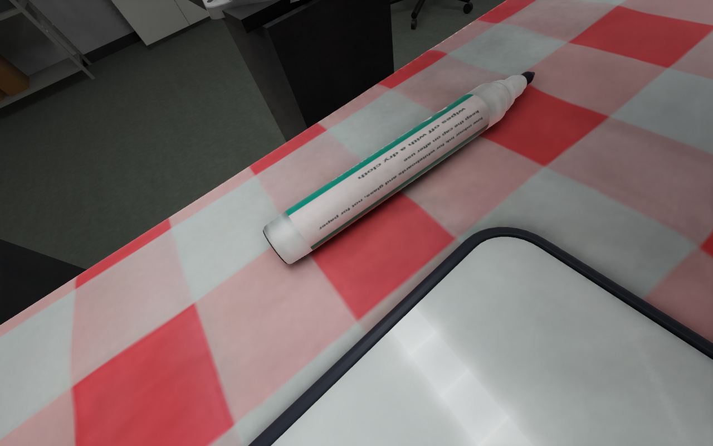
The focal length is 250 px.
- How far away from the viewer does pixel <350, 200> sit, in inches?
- 3.2 in.
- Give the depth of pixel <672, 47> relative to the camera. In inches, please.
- 4.4 in.
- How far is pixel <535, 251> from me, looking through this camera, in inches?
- 2.8 in.
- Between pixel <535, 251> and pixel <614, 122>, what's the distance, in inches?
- 2.8 in.
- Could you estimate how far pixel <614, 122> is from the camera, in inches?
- 3.8 in.
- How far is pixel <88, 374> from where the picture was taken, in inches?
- 3.1 in.
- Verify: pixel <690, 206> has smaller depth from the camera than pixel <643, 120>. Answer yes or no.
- Yes.
